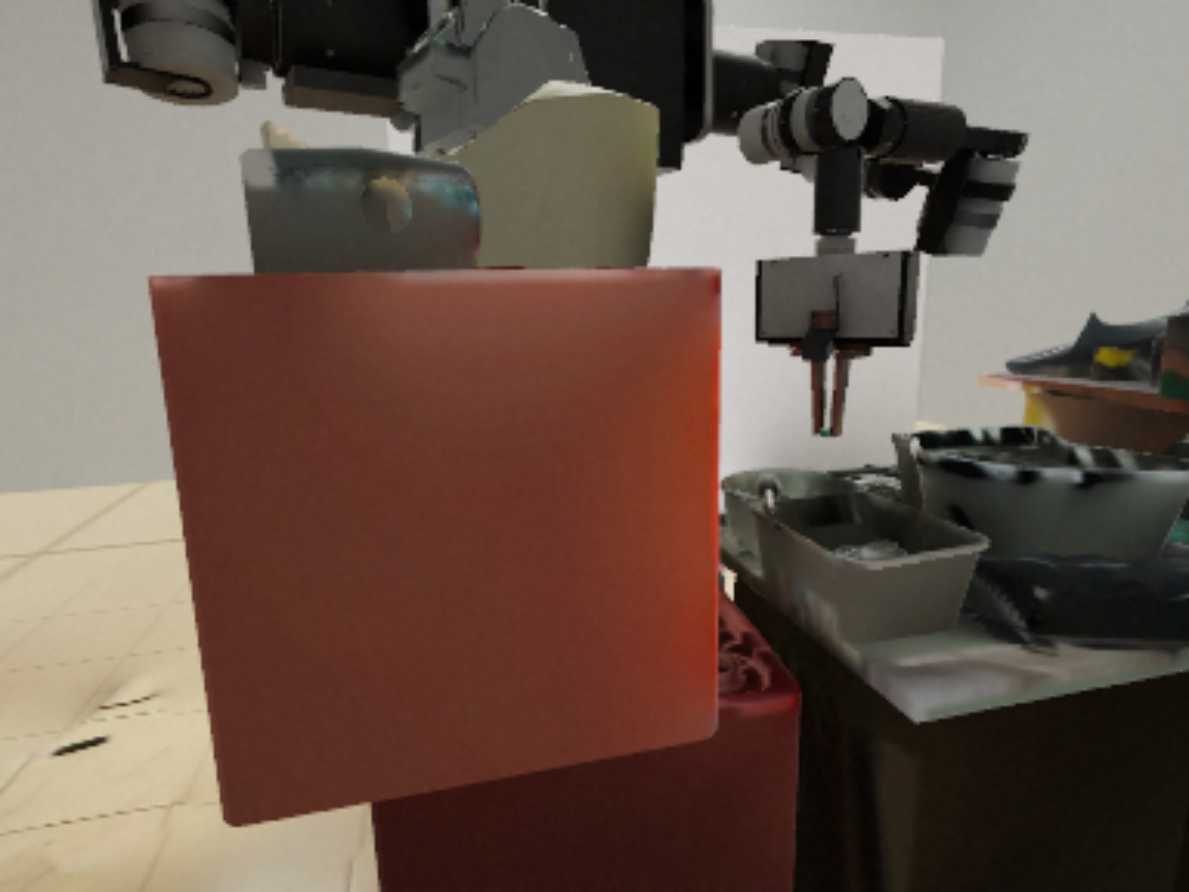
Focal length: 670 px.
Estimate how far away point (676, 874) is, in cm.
42.9
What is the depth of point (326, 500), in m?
0.310
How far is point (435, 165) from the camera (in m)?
0.324
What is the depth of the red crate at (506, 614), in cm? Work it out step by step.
Real span: about 25.9 cm
Edge pixels: (185, 551), (717, 537)
Apparent span = sqrt((717 - 185)^2 + (551 - 537)^2) = 532 px
Distance = focal length * real span / apparent span = 670 * 25.9 / 532 = 32.6 cm
